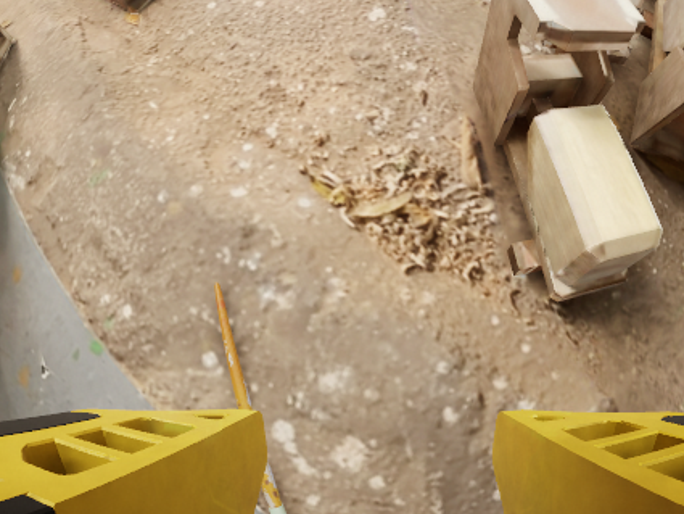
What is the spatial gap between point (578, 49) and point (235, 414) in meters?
0.295

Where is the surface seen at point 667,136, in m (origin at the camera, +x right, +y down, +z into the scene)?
(0.350, -0.122, 0.351)

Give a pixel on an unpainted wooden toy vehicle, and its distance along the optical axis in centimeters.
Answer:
(581,227), 25.8 centimeters

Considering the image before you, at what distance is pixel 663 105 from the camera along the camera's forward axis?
0.301 m

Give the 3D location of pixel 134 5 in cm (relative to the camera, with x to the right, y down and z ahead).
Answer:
(-28.1, -31.5, 44.2)

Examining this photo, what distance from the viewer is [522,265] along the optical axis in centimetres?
33.8

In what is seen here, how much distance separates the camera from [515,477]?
0.068m

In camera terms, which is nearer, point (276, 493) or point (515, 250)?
point (276, 493)

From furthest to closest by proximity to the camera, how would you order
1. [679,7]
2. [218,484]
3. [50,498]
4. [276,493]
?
[679,7] > [276,493] > [218,484] > [50,498]

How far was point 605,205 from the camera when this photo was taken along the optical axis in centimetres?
25.3

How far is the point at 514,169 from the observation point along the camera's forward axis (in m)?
0.360

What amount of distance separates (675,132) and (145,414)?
502 mm

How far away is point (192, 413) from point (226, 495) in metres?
0.018

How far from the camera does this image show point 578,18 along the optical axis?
0.224 metres

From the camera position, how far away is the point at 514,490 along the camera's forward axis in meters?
0.068

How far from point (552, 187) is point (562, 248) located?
4.7 cm

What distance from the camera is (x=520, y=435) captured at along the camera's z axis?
6.7 cm

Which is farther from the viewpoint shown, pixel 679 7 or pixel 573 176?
pixel 679 7
